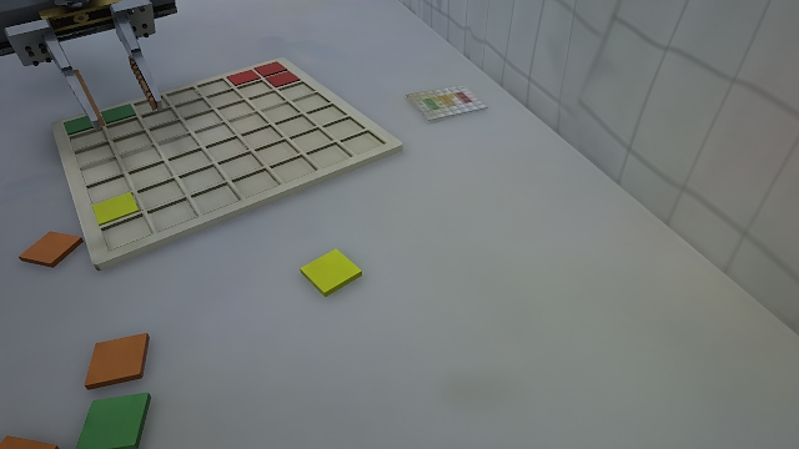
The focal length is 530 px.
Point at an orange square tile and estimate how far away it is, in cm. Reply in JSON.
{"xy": [61, 243], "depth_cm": 32.4}
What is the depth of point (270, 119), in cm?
43.8
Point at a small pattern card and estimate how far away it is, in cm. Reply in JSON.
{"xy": [435, 101], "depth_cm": 44.6}
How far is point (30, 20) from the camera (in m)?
0.357
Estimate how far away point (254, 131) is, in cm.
42.1
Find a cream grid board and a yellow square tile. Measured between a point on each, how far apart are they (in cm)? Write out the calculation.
Cream grid board: at (285, 141), depth ≈ 40.7 cm
Yellow square tile: at (332, 265), depth ≈ 29.5 cm
Gap in the image plane ≈ 10.0 cm
Depth gap = 40.7 − 29.5 = 11.2 cm
Straight-line distance = √(gap in the image plane² + depth gap²) = √(10.0² + 11.2²) = 15.0 cm
